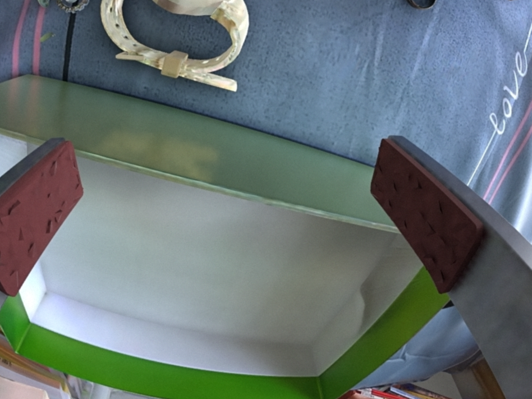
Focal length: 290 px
What is the distance between the camera and the surface at (171,115)? A rough figure will do. Tell me briefly. Answer: Roughly 14 cm.
What is the distance between the camera and the surface at (162,354)? A rough figure will do. Tell me briefly. Answer: Roughly 21 cm.
What is the distance between the camera and the surface at (146,358)? A rough figure will do. Tell me briefly. Answer: Roughly 20 cm.
